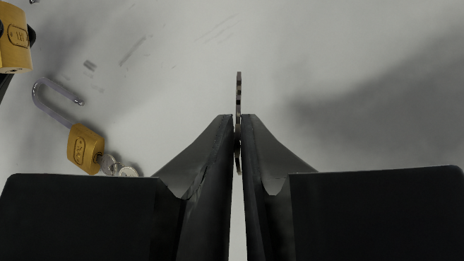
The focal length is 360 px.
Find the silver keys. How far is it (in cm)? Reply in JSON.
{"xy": [109, 160], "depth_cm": 23.5}
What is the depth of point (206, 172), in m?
0.09
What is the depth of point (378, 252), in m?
0.03
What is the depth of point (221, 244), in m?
0.10
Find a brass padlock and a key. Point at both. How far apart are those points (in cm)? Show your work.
Brass padlock: at (18, 43), depth: about 14.8 cm
Key: at (237, 129), depth: about 14.4 cm
Difference in the image plane: about 11.0 cm
Depth difference = 14.8 - 14.4 = 0.4 cm
Straight-line distance = sqrt(difference in the image plane^2 + depth difference^2) = sqrt(11.0^2 + 0.4^2) = 11.0 cm
